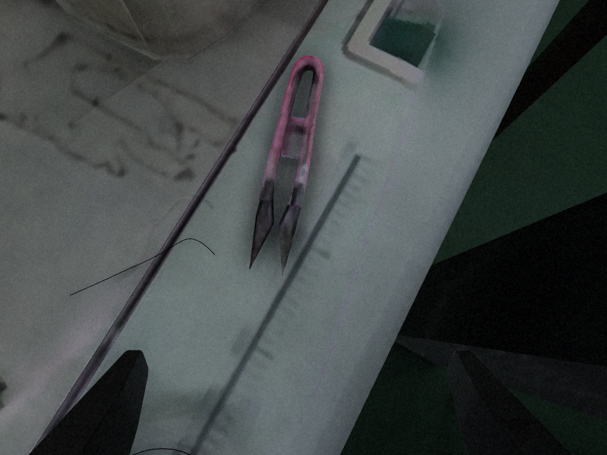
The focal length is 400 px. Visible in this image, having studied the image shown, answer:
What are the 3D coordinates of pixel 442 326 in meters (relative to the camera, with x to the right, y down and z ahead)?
(0.177, 0.126, 0.513)

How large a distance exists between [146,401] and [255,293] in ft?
0.211

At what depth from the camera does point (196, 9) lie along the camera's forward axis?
0.183 metres

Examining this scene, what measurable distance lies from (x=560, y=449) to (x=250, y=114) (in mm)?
173

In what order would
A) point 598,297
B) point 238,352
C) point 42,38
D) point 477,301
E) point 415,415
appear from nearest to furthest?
point 238,352
point 42,38
point 598,297
point 477,301
point 415,415

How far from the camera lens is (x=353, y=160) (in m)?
0.194

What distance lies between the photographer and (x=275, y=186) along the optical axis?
0.625 feet

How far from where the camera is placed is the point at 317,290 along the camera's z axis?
0.179m

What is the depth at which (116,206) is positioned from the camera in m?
0.187

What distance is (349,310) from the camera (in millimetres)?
178

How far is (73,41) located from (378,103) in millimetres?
164

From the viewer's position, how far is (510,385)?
529 mm

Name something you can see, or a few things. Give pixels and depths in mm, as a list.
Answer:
- pink thread snips [286,142]: 189 mm

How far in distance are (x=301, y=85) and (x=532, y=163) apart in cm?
96.1

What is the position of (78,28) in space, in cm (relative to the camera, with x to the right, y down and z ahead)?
(-12.0, -10.6, 20.9)

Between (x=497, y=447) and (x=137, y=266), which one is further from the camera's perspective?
(x=137, y=266)

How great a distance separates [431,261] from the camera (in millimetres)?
189

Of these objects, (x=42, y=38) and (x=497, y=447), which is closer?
(x=497, y=447)
